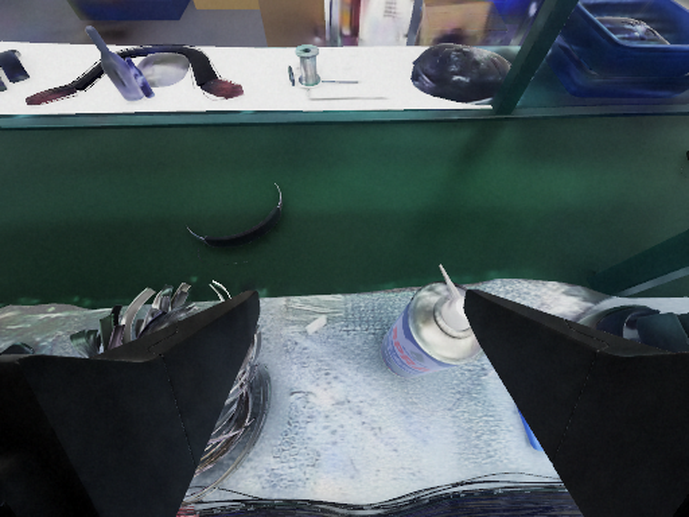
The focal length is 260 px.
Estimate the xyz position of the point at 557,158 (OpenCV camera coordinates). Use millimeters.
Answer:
(455, -214, 553)

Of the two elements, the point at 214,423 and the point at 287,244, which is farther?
the point at 287,244

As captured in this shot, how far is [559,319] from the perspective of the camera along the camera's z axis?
7.5cm

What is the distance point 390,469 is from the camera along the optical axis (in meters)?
0.291

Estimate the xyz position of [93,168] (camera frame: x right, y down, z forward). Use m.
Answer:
(-0.502, -0.179, 0.518)

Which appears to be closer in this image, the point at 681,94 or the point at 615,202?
the point at 615,202

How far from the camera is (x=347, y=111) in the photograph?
60.1cm

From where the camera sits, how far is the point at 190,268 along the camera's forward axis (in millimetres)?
418

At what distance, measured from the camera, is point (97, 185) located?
1.635 ft

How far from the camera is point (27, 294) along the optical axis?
0.394 m

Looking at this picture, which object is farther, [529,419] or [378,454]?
[378,454]

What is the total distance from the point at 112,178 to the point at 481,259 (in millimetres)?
704

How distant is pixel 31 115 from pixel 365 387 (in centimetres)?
90.2

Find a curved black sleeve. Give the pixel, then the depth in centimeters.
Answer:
(269, 224), 44.2 centimeters

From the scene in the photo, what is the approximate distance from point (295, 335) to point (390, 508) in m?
0.213

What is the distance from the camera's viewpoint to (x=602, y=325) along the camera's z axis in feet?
1.098

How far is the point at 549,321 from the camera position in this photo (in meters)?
0.074

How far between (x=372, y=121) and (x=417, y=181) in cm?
19.5
